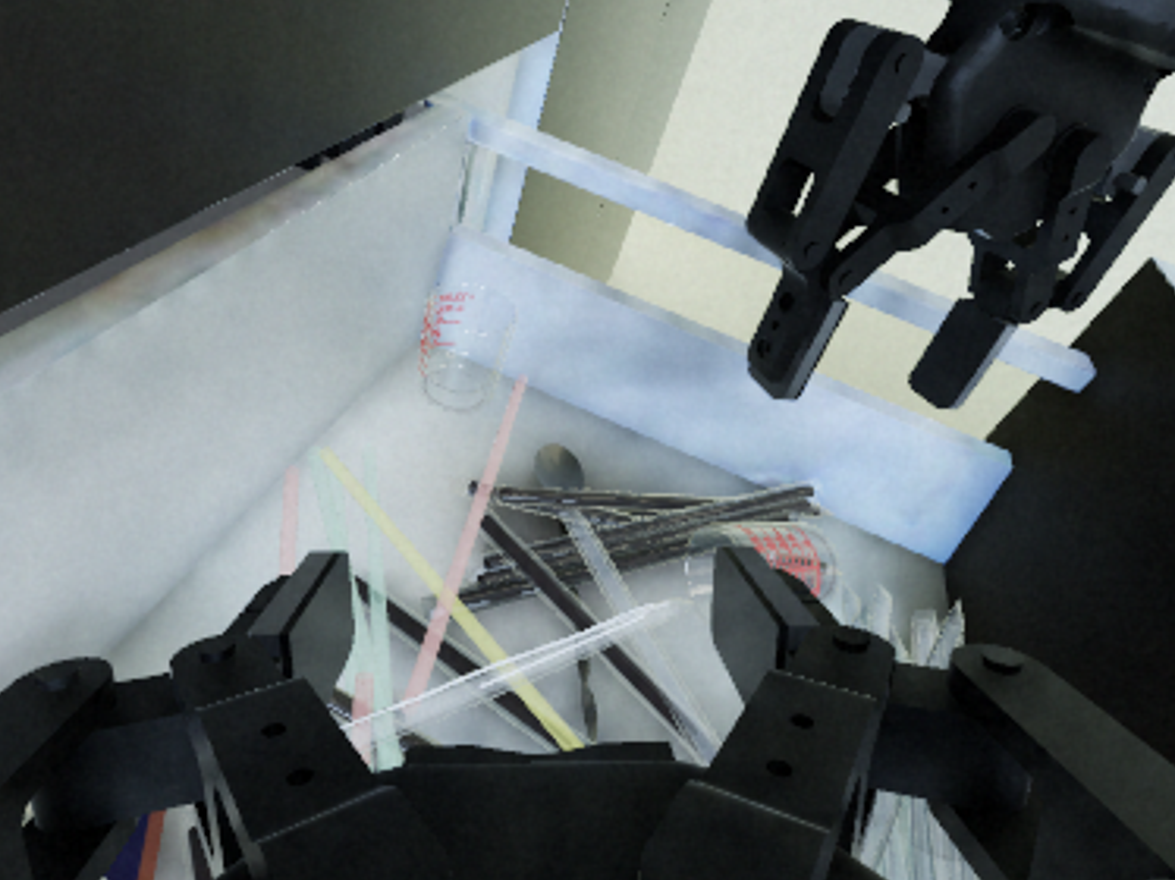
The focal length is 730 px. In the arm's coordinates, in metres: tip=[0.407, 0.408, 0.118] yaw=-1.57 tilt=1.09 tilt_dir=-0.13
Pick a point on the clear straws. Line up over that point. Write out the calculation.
Clear straws: pixel (416, 718)
Where the gripper would land: (438, 812)
Offset right in the picture ≈ -0.013 m
Offset up in the picture ≈ 0.012 m
Picture right, in the arm's axes = (cos(yaw), sin(yaw)) = (cos(-1.57), sin(-1.57)) = (0.001, -1.000)
Picture up, in the arm's axes = (-sin(yaw), cos(yaw)) = (1.000, 0.001)
Move = offset right × picture right + offset up × picture up = -0.013 × (0.001, -1.000) + 0.012 × (1.000, 0.001) = (0.012, 0.013) m
Goal = tip + move = (0.407, 0.408) + (0.012, 0.013) = (0.419, 0.421) m
Distance to move = √(0.012² + 0.013²) = 0.018 m
Lined up before moving (within 0.02 m)? 0.018 < 0.02, so yes
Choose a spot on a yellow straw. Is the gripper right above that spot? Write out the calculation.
Yellow straw: pixel (394, 532)
Where the gripper would land: (438, 812)
Offset right in the picture ≈ -0.028 m
Offset up in the picture ≈ 0.097 m
Picture right, in the arm's axes = (cos(yaw), sin(yaw)) = (cos(-1.57), sin(-1.57)) = (0.001, -1.000)
Picture up, in the arm's axes = (-sin(yaw), cos(yaw)) = (1.000, 0.001)
Move = offset right × picture right + offset up × picture up = -0.028 × (0.001, -1.000) + 0.097 × (1.000, 0.001) = (0.097, 0.028) m
Goal = tip + move = (0.407, 0.408) + (0.097, 0.028) = (0.504, 0.436) m
Distance to move = √(0.097² + 0.028²) = 0.101 m
Lined up (within 0.02 m)? 0.101 ≥ 0.02, so no
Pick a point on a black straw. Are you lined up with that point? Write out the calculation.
Black straw: pixel (617, 545)
Where the gripper would land: (438, 812)
Offset right in the picture ≈ 0.066 m
Offset up in the picture ≈ 0.111 m
Picture right, in the arm's axes = (cos(yaw), sin(yaw)) = (cos(-1.57), sin(-1.57)) = (0.001, -1.000)
Picture up, in the arm's axes = (-sin(yaw), cos(yaw)) = (1.000, 0.001)
Move = offset right × picture right + offset up × picture up = 0.066 × (0.001, -1.000) + 0.111 × (1.000, 0.001) = (0.111, -0.066) m
Goal = tip + move = (0.407, 0.408) + (0.111, -0.066) = (0.518, 0.342) m
Distance to move = √(0.111² + (-0.066)²) = 0.129 m
Lined up (within 0.02 m)? 0.129 ≥ 0.02, so no
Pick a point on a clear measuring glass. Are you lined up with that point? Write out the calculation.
Clear measuring glass: pixel (463, 356)
Where the gripper would land: (438, 812)
Offset right in the picture ≈ -0.010 m, ignoring height (the point only appears right of the landing spot because of the viewpoint)
Offset up in the picture ≈ 0.192 m
Picture right, in the arm's axes = (cos(yaw), sin(yaw)) = (cos(-1.57), sin(-1.57)) = (0.001, -1.000)
Picture up, in the arm's axes = (-sin(yaw), cos(yaw)) = (1.000, 0.001)
Move = offset right × picture right + offset up × picture up = -0.010 × (0.001, -1.000) + 0.192 × (1.000, 0.001) = (0.192, 0.010) m
Goal = tip + move = (0.407, 0.408) + (0.192, 0.010) = (0.599, 0.418) m
Distance to move = √(0.192² + 0.010²) = 0.192 m
Lined up (within 0.02 m)? 0.192 ≥ 0.02, so no
